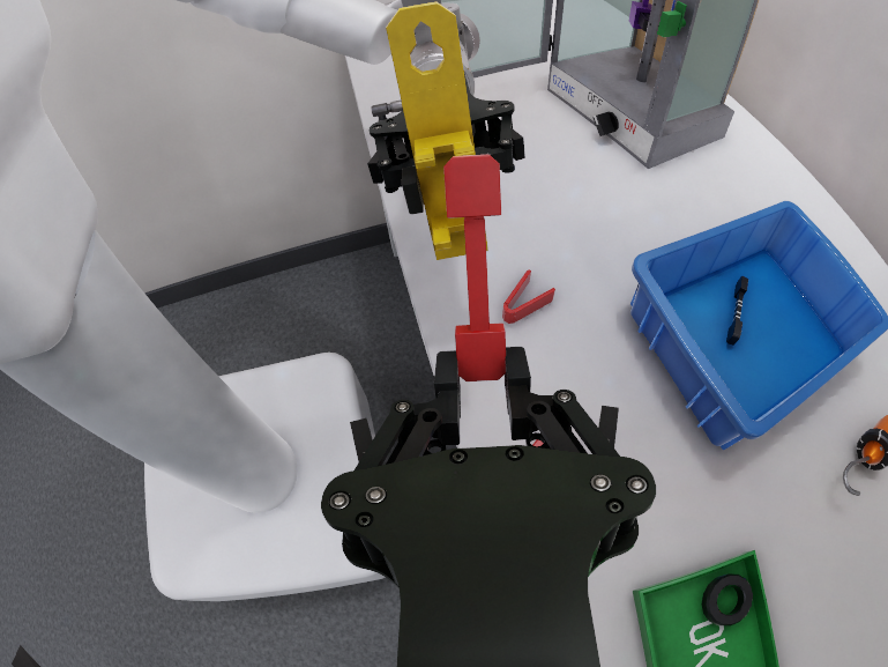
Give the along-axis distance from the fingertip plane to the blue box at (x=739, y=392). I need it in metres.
0.131
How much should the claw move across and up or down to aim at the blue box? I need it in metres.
right by 0.244; down by 0.153
